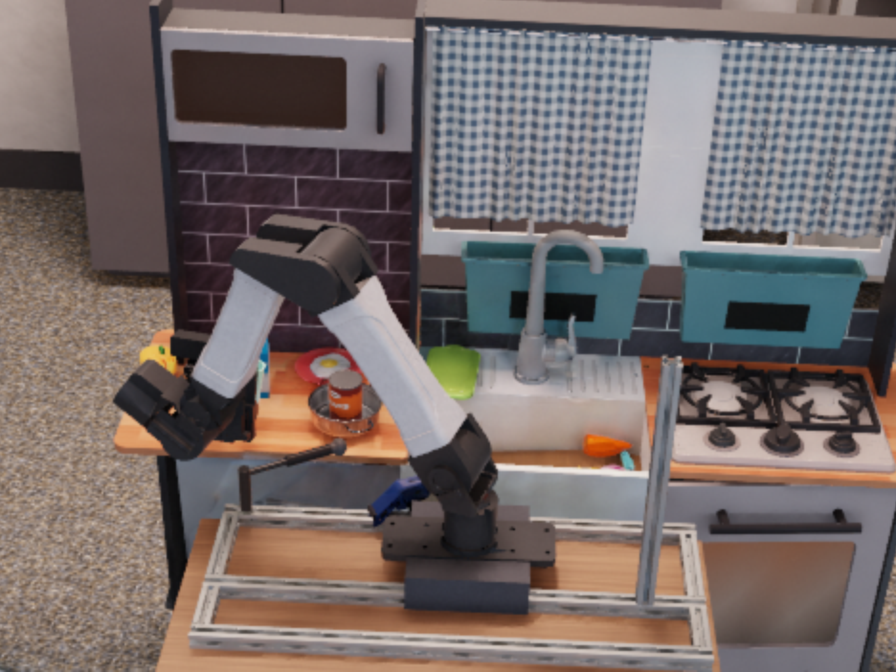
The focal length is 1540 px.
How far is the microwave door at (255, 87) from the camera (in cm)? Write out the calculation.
Actual size ≈ 31.5 cm
Edge pixels: (164, 83), (413, 95)
Size in the image = √((413 - 164)² + (95 - 83)²) = 249 px
Depth = focal length × actual size / size in the image = 1540 × 31.5 / 249 = 194.8 cm
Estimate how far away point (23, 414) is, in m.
2.953
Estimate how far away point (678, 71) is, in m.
2.000
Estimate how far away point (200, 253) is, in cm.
211.6
